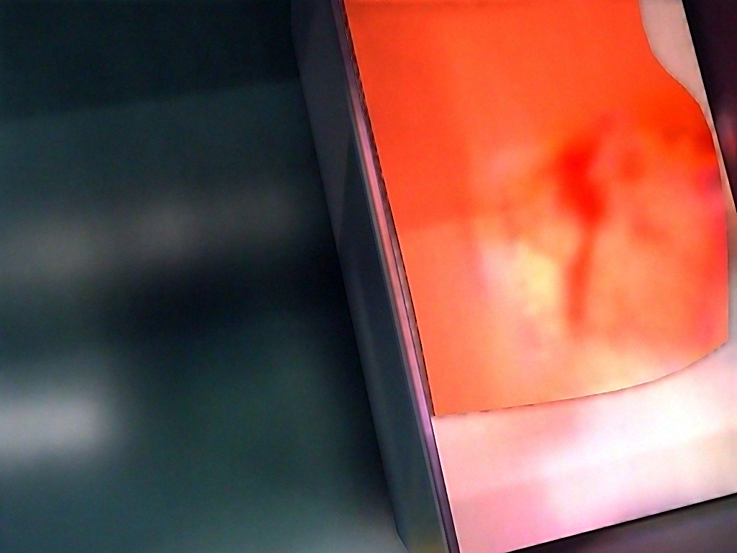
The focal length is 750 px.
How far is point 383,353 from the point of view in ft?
2.087

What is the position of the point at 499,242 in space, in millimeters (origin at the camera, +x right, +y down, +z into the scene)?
(124, -32, 715)

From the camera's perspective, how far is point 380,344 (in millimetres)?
649

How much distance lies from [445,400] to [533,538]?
15.2 centimetres

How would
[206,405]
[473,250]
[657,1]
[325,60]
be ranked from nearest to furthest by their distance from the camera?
[325,60] < [473,250] < [657,1] < [206,405]

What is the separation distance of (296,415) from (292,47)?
442 millimetres

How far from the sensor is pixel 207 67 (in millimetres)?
903

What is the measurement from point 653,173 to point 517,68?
16.9 centimetres

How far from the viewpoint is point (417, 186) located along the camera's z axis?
712 millimetres

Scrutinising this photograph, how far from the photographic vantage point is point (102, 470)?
0.841 meters

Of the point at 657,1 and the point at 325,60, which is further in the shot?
the point at 657,1

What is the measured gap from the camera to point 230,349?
2.856ft

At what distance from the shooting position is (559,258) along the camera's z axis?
720 mm

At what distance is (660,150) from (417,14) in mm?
274

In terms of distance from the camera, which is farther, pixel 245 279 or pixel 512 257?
pixel 245 279

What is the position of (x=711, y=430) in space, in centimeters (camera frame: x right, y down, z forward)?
(33.1, 14.9, 72.6)

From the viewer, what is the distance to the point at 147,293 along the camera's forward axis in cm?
86.7

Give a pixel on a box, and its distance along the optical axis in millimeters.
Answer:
[437, 535], 540 millimeters
